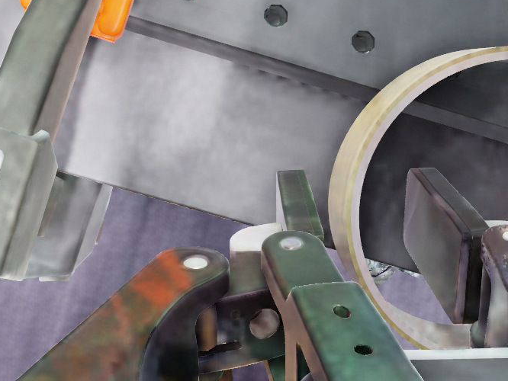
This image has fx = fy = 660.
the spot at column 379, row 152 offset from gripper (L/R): 0.5 in right
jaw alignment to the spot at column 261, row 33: 0.9 in left; 1.5 in up
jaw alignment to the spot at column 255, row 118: 0.9 in left; 0.6 in up
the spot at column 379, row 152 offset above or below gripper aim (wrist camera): 0.2 in up
